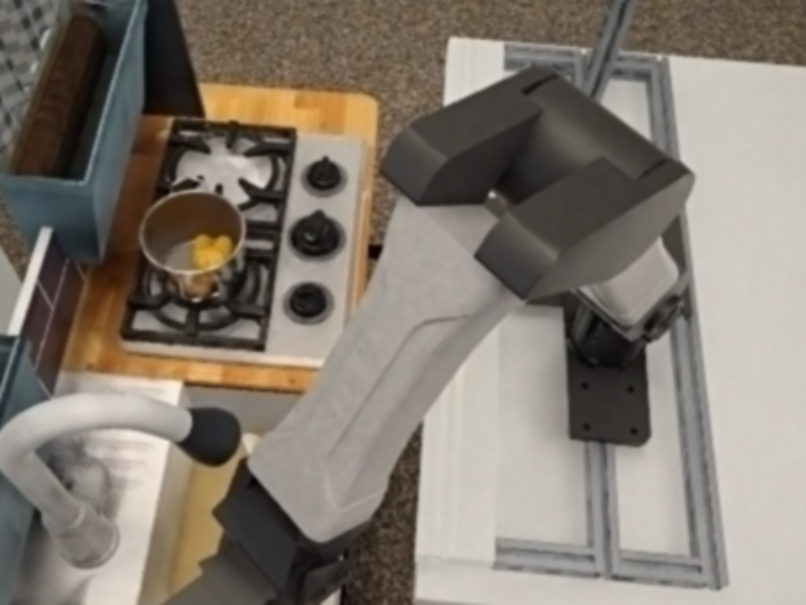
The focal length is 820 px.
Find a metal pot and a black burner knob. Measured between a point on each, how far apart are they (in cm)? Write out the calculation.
Metal pot: at (164, 234), depth ≈ 76.7 cm
Black burner knob: at (322, 232), depth ≈ 80.6 cm
Difference across the image ≈ 14.5 cm
Depth difference = 80.6 − 76.7 = 3.9 cm
Straight-line distance = √(difference across the image² + depth difference²) = √(14.5² + 3.9²) = 15.0 cm
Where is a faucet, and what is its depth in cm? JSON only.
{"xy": [207, 433], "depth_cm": 54.7}
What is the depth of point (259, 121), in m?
0.917
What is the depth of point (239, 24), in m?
1.765
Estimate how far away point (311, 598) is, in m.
0.479
